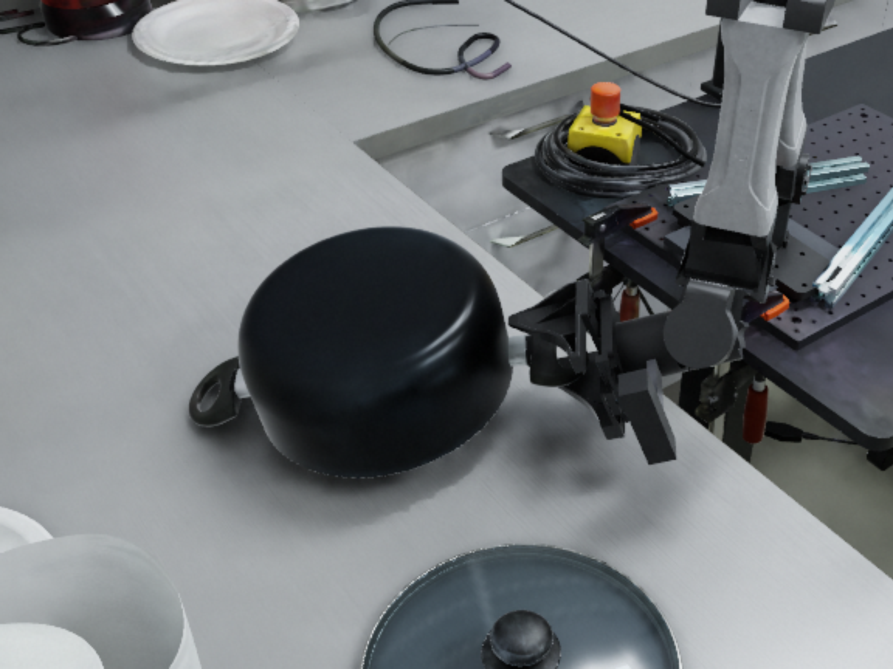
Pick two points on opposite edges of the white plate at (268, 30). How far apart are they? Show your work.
Actual span: about 23.7 cm
Opposite edges: (133, 32), (297, 32)
Span in the image = 297 - 133 = 164 px
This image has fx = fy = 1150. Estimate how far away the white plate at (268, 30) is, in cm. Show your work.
Distance = focal length * actual span / span in the image = 1150 * 23.7 / 164 = 166.2 cm
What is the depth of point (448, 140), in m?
1.648
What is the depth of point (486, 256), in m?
1.319
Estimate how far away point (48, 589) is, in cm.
62.9
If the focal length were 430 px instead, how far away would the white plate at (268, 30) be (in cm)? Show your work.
Distance = focal length * actual span / span in the image = 430 * 23.7 / 164 = 62.1 cm
